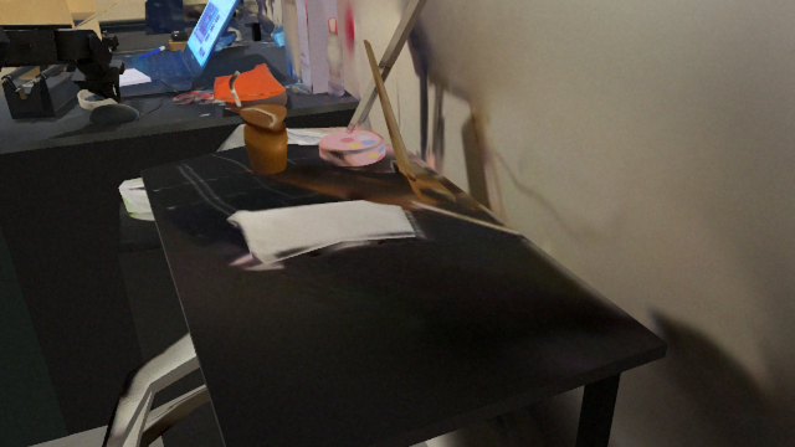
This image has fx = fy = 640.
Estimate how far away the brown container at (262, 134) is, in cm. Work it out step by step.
True span ≈ 11.9 cm
Opposite edges: (262, 104), (266, 173)
Span in the image = sqrt((266 - 262)^2 + (173 - 104)^2) = 69 px
Depth = focal length * true span / span in the image = 640 * 11.9 / 69 = 110.4 cm
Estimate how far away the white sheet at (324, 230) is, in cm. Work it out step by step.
True span ≈ 23.7 cm
Opposite edges: (242, 238), (409, 223)
Span in the image = sqrt((409 - 242)^2 + (238 - 223)^2) = 168 px
Depth = focal length * true span / span in the image = 640 * 23.7 / 168 = 90.3 cm
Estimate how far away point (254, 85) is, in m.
1.445
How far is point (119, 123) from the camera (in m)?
1.383
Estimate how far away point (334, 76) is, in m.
1.536
